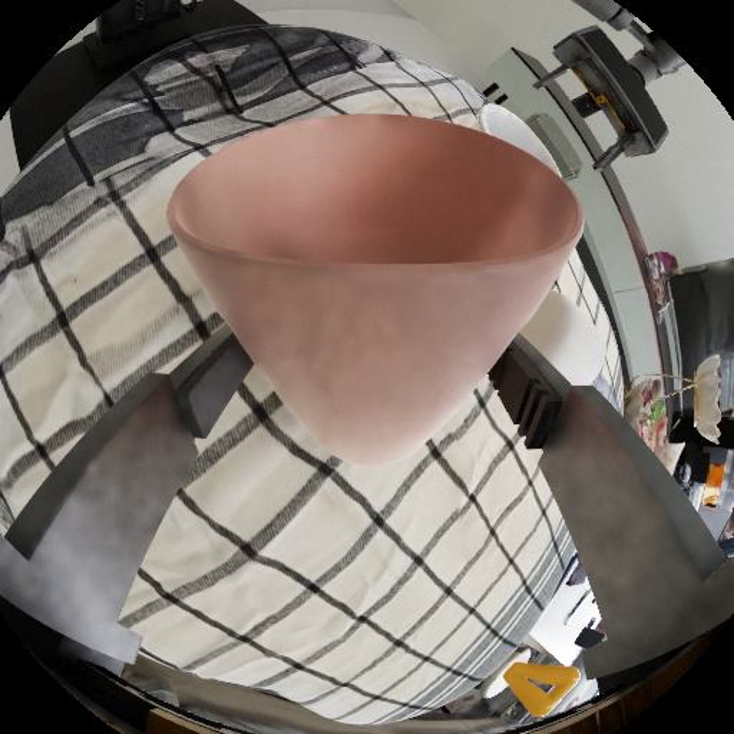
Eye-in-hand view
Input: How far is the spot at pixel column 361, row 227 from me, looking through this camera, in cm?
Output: 9.5 centimeters
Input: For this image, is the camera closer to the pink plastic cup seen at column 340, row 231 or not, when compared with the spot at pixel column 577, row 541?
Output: no
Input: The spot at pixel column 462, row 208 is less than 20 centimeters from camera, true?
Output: yes
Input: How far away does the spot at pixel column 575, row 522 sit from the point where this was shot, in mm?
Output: 38 millimeters
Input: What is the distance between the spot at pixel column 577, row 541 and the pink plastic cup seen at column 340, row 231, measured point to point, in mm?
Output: 105 millimeters
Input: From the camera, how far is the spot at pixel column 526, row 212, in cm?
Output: 5.7 centimeters
